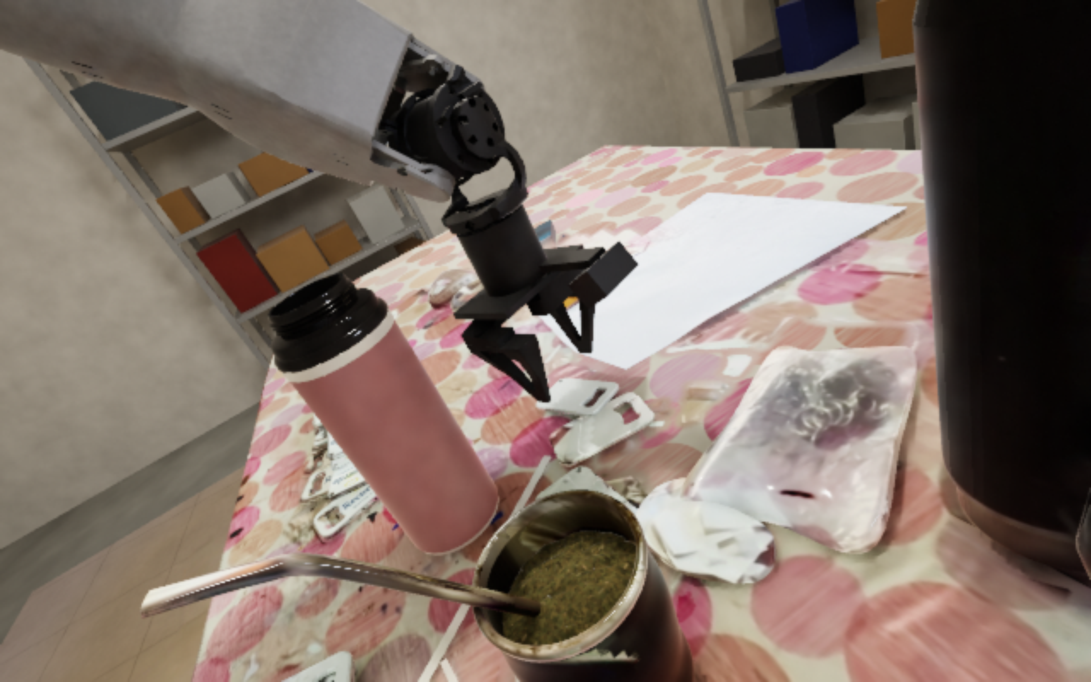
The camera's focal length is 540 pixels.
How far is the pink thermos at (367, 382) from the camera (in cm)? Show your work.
Actual size ≈ 21.2 cm
Edge pixels: (296, 290), (484, 531)
Size in the image = √((484 - 296)² + (531 - 290)²) = 306 px
Depth = focal length × actual size / size in the image = 540 × 21.2 / 306 = 37.4 cm
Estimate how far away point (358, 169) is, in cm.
37.5
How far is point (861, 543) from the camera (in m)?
0.28
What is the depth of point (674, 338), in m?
0.51
